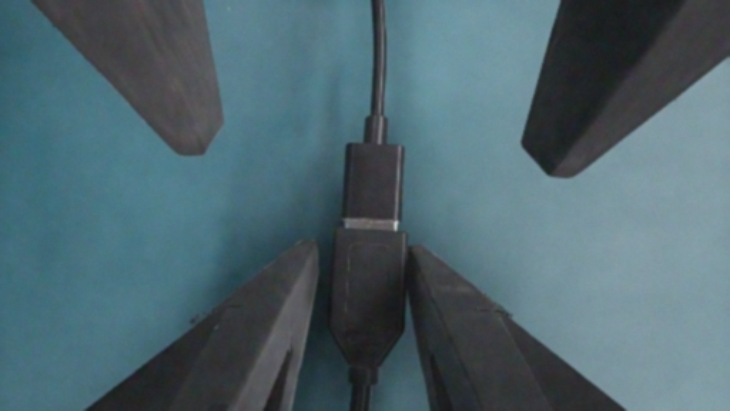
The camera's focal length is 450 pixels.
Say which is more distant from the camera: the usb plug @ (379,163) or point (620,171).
point (620,171)

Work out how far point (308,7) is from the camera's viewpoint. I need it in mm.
132 mm

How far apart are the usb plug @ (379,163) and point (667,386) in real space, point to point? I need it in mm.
98 mm

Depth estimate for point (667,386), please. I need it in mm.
119 mm

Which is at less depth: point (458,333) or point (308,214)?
point (458,333)

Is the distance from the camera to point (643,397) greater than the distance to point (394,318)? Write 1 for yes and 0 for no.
1

